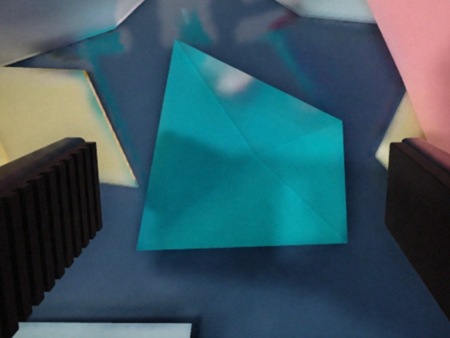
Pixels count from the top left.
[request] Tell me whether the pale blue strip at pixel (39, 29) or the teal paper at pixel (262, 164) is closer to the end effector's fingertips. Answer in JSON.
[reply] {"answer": "teal paper"}
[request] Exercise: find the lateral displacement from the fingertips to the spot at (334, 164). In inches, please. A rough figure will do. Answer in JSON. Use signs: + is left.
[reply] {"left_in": -1}
